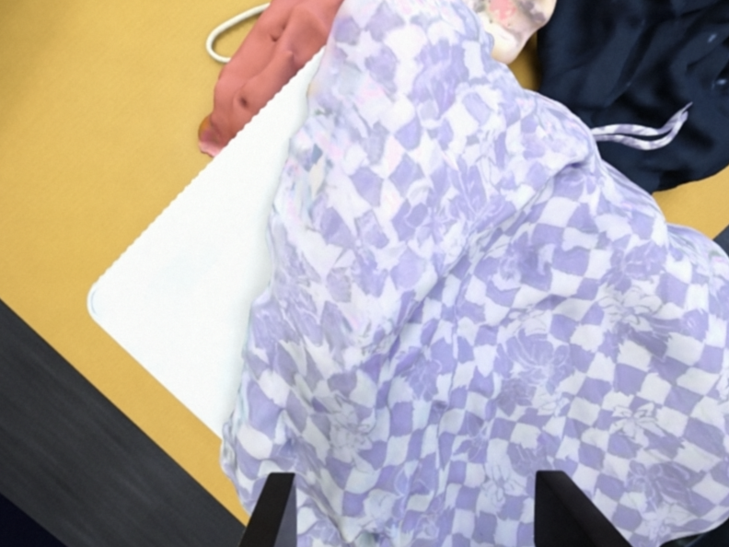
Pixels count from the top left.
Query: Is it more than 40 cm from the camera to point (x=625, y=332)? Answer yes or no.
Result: No.
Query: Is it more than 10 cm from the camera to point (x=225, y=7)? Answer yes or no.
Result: Yes.
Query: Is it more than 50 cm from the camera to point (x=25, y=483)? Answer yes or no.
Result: Yes.
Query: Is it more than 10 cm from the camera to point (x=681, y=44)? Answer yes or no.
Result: Yes.
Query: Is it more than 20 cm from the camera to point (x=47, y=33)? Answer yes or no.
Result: Yes.
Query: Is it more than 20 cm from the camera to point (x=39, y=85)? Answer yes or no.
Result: Yes.
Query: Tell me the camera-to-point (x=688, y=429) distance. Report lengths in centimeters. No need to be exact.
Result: 16 cm.
